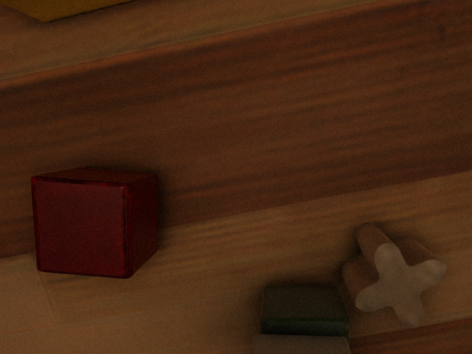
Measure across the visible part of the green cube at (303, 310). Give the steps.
Physical span ≈ 3.0 cm
Edges: (261, 306), (349, 316)
Span in pixels = √((349 − 261)² + (316 − 306)²) = 89 px
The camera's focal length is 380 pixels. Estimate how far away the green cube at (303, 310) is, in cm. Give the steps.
Depth = focal length × physical span / span in pixels = 380 × 3.0 / 89 = 12.8 cm
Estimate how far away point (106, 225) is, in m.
0.114
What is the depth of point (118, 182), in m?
0.112
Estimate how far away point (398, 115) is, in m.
0.135
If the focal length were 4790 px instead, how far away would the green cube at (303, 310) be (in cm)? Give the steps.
Depth = focal length × physical span / span in pixels = 4790 × 3.0 / 89 = 161.5 cm
